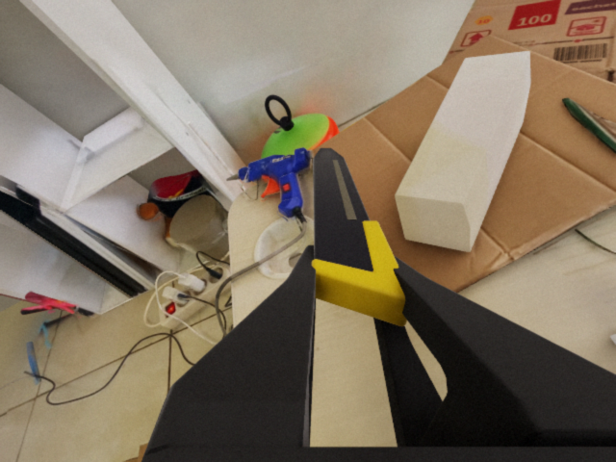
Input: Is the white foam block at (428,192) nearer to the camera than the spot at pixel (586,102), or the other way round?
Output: white foam block at (428,192)
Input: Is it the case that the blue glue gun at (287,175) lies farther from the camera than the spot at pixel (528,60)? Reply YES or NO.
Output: YES
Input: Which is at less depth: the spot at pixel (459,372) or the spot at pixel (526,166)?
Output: spot at pixel (459,372)
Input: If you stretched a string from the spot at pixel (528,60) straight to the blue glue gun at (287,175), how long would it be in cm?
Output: 24.6
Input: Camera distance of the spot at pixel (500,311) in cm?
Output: 21.9
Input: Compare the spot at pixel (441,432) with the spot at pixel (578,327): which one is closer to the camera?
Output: spot at pixel (441,432)
